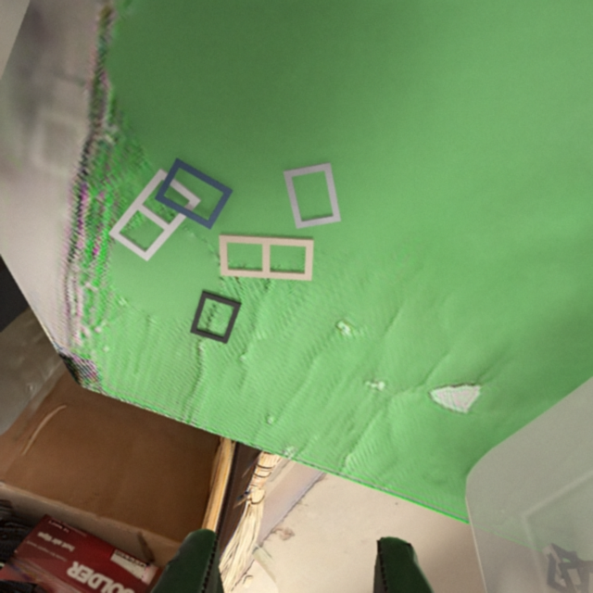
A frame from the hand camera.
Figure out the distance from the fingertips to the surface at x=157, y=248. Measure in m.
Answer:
0.123 m
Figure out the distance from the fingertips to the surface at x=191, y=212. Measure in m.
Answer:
0.114 m
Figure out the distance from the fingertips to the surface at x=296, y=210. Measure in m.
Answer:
0.111 m
